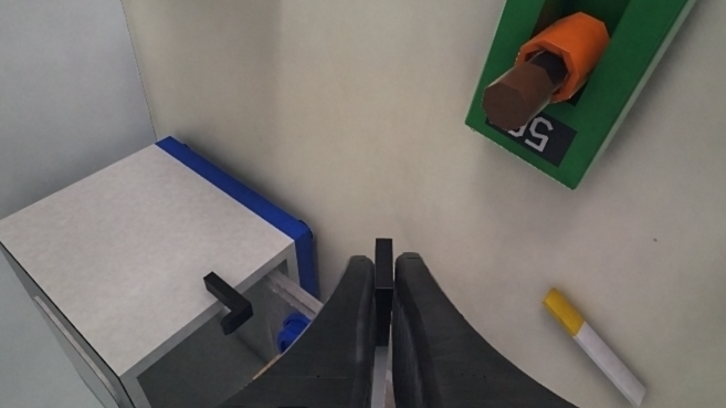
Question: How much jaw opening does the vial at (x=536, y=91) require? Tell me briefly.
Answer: Somewhere near 1.7 cm.

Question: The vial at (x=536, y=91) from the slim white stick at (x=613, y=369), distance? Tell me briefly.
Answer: 19.4 cm

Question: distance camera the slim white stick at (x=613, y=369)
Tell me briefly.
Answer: Looks like 27.9 cm.

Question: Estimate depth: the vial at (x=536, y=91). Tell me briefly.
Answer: Roughly 16.3 cm.

